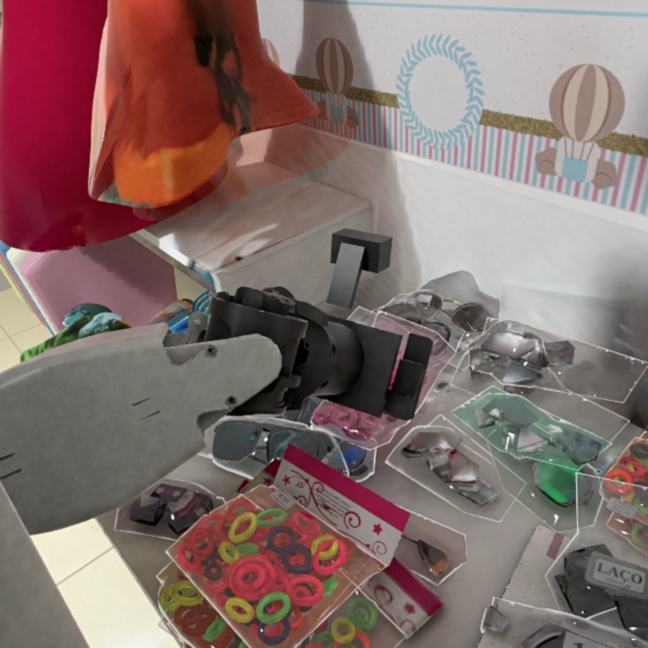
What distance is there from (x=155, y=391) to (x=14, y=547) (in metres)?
0.236

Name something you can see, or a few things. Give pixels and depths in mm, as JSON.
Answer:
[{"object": "bagged silvery bow", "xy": [539, 355], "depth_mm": 601}, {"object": "clear plastic packet", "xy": [480, 486], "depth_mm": 536}, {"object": "green plastic packet", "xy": [505, 413], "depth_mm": 571}, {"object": "bagged round sunglasses", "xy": [455, 292], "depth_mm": 728}, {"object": "multicolour hair tie pack", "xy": [299, 555], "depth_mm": 446}]

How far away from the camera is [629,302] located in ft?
1.914

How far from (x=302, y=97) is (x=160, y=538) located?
0.494m

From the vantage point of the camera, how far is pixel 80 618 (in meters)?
1.497

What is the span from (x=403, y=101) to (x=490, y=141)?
0.123 m

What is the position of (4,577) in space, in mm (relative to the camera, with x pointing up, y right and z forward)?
(-39, -49, 95)

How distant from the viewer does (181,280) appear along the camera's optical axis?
146.7 cm

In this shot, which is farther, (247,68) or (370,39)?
(370,39)

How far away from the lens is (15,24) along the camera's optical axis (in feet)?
2.368

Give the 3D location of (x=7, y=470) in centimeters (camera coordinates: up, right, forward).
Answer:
(-7.5, -16.3, 31.9)

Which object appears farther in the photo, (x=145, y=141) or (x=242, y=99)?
(x=242, y=99)

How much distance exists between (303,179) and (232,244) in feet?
0.684

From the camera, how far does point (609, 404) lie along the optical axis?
651mm

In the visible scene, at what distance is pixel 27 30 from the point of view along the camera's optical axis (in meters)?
0.718

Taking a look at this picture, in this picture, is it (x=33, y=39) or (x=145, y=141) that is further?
(x=33, y=39)

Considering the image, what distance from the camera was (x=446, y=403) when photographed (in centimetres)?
65.7

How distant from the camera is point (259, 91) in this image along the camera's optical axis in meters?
0.608
